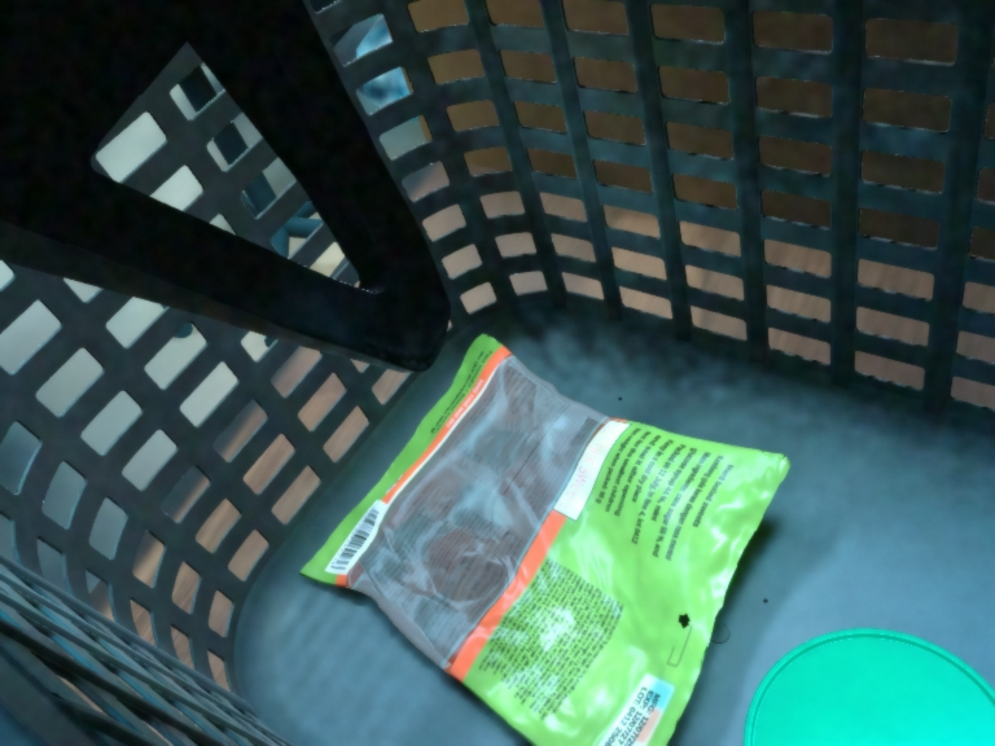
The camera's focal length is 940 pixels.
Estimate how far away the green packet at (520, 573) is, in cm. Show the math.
Physical size ~ 12.6 cm
Edge pixels: (470, 691), (592, 409)
Size in the image = sqrt((592 - 470)**2 + (691 - 409)**2) = 307 px
Depth = focal length * physical size / size in the image = 940 * 12.6 / 307 = 38.6 cm
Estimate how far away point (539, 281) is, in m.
0.534
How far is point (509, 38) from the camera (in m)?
0.361
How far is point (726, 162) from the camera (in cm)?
34.1
